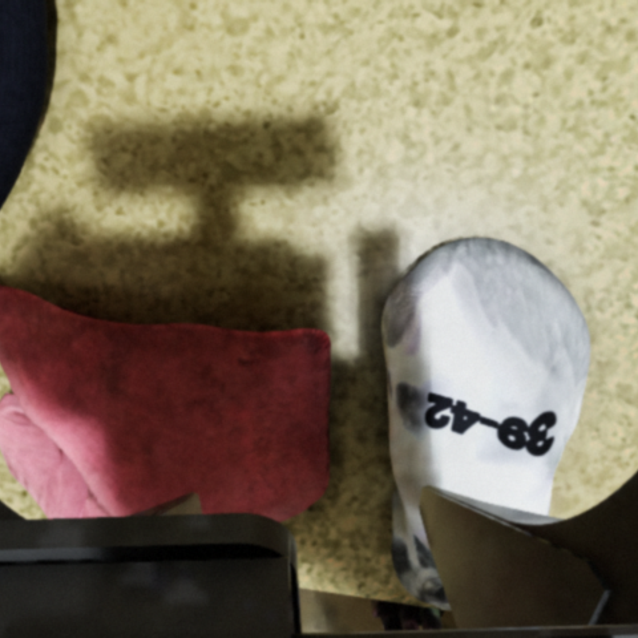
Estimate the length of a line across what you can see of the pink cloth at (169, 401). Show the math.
Actual size ≈ 14.0 cm
Edges: (1, 398), (329, 404)
Size in the image = √((329 - 1)² + (404 - 398)²) = 328 px
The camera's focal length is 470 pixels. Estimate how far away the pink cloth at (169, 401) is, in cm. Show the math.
Distance from the camera = focal length × actual size / size in the image = 470 × 14.0 / 328 = 20.1 cm
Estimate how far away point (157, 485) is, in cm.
19.6
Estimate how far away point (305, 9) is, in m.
0.187
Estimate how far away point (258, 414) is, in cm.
19.0
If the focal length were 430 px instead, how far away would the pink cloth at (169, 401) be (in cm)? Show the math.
Distance from the camera = focal length × actual size / size in the image = 430 × 14.0 / 328 = 18.4 cm
